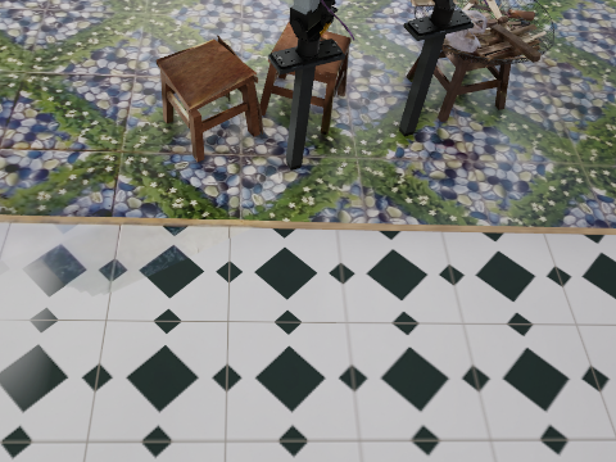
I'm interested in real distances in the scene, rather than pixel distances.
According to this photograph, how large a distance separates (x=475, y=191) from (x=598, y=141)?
59.1 cm

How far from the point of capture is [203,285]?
1695 millimetres

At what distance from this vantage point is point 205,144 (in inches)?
87.03

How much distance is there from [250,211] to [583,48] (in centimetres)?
171.4

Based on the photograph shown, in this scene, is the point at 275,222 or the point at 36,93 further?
the point at 36,93

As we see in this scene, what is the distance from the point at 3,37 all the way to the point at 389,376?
2.000 metres

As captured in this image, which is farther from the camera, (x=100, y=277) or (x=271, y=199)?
(x=271, y=199)

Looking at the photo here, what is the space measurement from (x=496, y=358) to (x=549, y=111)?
1.248 m

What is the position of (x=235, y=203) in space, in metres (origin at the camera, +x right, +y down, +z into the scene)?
(-0.237, -0.090, 2.060)

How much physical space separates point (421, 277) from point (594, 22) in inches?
72.34

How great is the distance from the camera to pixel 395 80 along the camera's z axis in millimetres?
2532

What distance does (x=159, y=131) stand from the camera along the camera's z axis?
2226mm

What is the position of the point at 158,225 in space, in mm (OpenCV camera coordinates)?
(-428, -17, 1802)

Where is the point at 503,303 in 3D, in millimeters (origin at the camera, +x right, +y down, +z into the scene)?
(533, 198, 1763)

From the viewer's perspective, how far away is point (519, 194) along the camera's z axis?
221.4cm

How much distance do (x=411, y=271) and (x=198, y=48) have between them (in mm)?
1020

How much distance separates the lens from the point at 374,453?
57.79 inches

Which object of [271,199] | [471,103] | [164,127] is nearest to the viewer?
[271,199]

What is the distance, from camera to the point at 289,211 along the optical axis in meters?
2.064

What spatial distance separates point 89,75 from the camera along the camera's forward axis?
7.784 feet

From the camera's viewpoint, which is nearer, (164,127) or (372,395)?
(372,395)

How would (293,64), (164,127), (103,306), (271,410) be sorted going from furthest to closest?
(164,127), (293,64), (103,306), (271,410)

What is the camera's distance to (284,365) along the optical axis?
1579 mm
